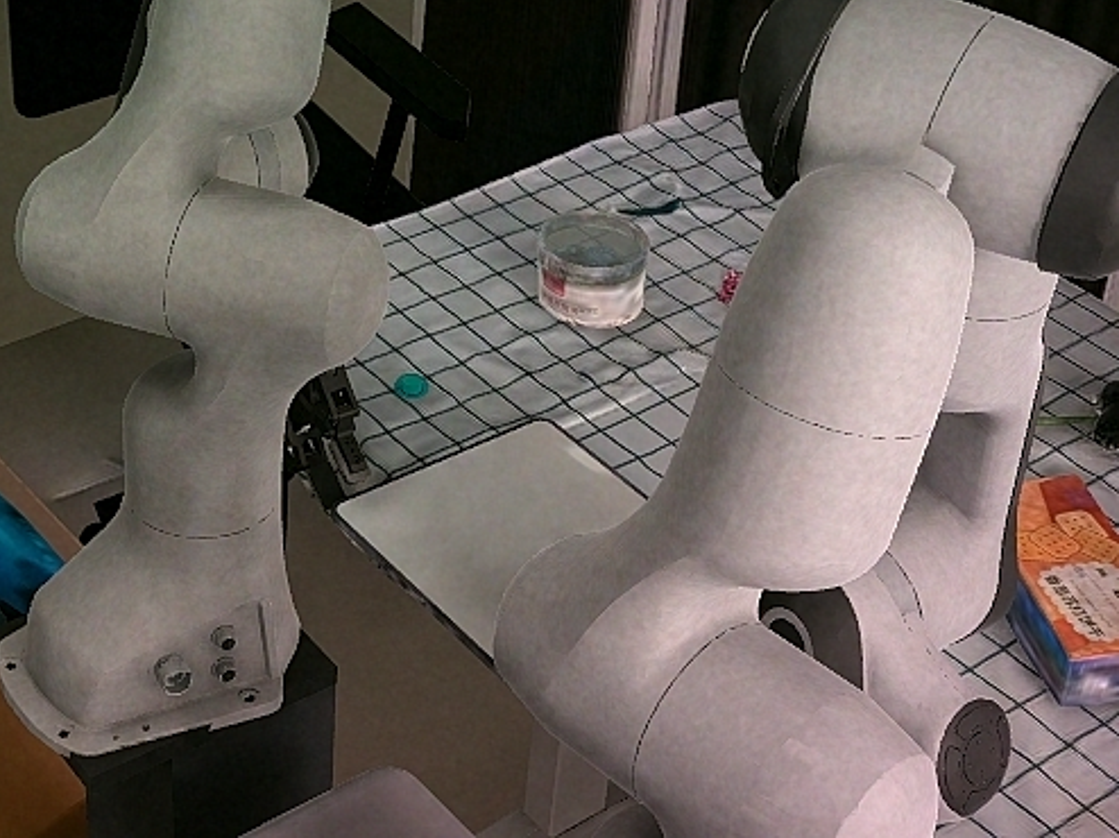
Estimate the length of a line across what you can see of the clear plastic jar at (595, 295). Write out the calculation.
Actual size: about 9.4 cm
Opposite edges: (539, 291), (642, 300)
Apparent size = sqrt((642 - 539)^2 + (300 - 291)^2) = 103 px
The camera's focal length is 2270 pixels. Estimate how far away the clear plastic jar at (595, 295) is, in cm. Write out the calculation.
Depth = focal length * actual size / apparent size = 2270 * 9.4 / 103 = 207.2 cm
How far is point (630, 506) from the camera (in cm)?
182.5
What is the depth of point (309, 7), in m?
1.424
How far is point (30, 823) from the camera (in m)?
2.242
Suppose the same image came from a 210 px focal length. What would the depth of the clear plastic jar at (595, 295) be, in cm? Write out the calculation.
Depth = focal length * actual size / apparent size = 210 * 9.4 / 103 = 19.2 cm
